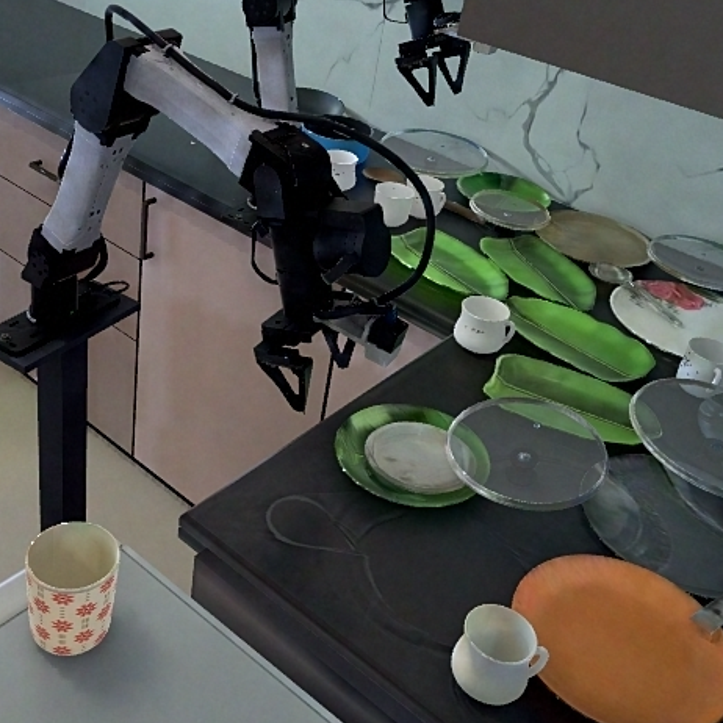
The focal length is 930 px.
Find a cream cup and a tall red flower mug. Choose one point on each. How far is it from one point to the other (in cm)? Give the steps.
Cream cup: pixel (499, 643), depth ~ 88.3 cm
Tall red flower mug: pixel (66, 607), depth ~ 79.8 cm
Gap in the image plane ~ 39.7 cm
Depth gap = 88.3 - 79.8 = 8.5 cm
Distance = sqrt(gap in the image plane**2 + depth gap**2) = sqrt(39.7**2 + 8.5**2) = 40.6 cm
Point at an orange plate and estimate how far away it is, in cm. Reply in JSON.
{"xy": [597, 667], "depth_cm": 89.0}
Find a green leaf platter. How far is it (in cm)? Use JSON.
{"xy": [532, 274], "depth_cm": 159.0}
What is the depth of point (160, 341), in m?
1.995
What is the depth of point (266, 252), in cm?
168.9
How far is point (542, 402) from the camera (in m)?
1.170
